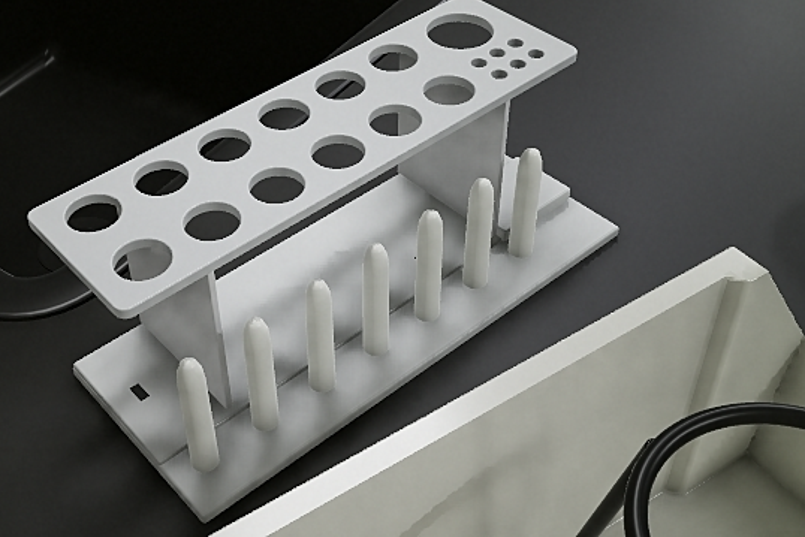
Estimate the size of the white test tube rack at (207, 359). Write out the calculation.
Physical size ≈ 25.6 cm
Opposite edges: (86, 389), (574, 48)
Apparent size = sqrt((574 - 86)^2 + (389 - 48)^2) = 595 px
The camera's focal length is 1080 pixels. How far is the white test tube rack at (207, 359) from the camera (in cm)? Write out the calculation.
Distance from the camera = focal length * physical size / apparent size = 1080 * 25.6 / 595 = 46.5 cm
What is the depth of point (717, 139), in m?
0.566
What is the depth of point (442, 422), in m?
0.299
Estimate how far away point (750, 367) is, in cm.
37.1
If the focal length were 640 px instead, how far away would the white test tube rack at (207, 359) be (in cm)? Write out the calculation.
Distance from the camera = focal length * physical size / apparent size = 640 * 25.6 / 595 = 27.5 cm
